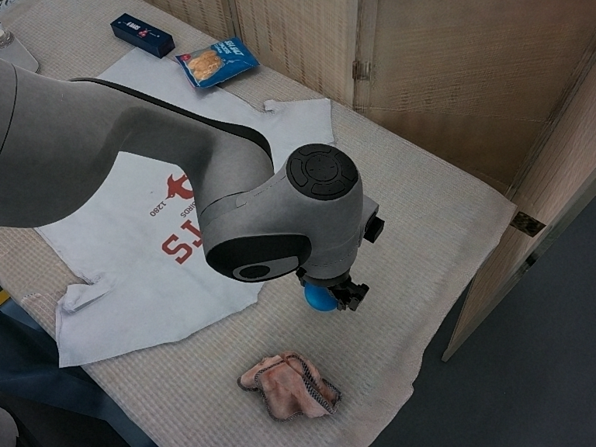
Comparing how far the spot at column 493, row 246 and the dark blue box near column 147, row 43 are from the camera, the farther is the dark blue box near column 147, row 43.
Comparing how far the blue snack bag near column 228, row 60 and the pink cloth near column 299, row 393 are from the camera, the farther is the blue snack bag.
Comparing how far the spot at column 177, row 137 and the spot at column 257, row 65 are from the camera, the farther is the spot at column 257, row 65.
Comparing how far the spot at column 155, row 88 and the spot at column 594, row 134 are from the camera, the farther is the spot at column 155, row 88.
Comparing how far the spot at column 92, row 143 and the spot at column 313, row 296 are from the camera, the farther is the spot at column 313, row 296.
Measured point to point, the pink cloth near column 299, row 393 and the dark blue box near column 147, row 43 are 868 mm apart.
The distance of the blue snack bag near column 228, row 60 from the spot at column 177, row 137 is about 641 mm.
